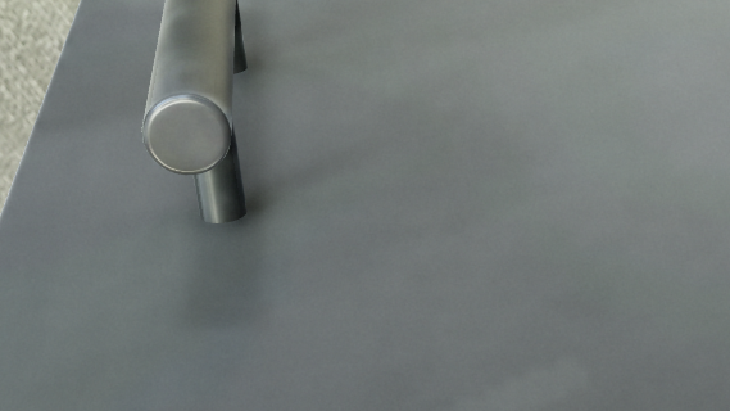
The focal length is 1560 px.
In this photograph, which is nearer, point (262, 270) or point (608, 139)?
point (262, 270)

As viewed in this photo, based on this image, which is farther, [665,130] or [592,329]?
[665,130]

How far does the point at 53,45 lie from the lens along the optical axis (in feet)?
3.09

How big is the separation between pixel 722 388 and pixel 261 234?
0.08 meters

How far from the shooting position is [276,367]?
203 millimetres

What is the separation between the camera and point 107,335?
21.5 centimetres

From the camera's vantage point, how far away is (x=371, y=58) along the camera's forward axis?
1.044 feet

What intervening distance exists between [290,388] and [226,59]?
51mm

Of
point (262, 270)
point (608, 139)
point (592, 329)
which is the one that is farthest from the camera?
point (608, 139)

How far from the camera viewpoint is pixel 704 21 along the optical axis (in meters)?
0.32

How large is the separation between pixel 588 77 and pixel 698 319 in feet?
0.32

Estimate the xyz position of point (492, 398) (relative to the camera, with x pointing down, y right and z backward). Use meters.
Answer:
(0.024, 0.016, -0.192)

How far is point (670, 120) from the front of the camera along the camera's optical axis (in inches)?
10.73

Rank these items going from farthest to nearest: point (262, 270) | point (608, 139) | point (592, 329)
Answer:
point (608, 139) > point (262, 270) > point (592, 329)

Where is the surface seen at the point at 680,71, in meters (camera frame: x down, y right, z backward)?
(-0.025, 0.059, -0.295)

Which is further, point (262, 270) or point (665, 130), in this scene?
point (665, 130)

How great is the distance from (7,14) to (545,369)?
785 millimetres

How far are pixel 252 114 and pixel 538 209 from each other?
72 millimetres

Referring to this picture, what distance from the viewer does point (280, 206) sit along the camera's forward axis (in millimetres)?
252

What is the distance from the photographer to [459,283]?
222 millimetres

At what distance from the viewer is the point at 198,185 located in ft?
0.81

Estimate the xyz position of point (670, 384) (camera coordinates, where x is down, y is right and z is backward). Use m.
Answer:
(0.022, 0.037, -0.192)
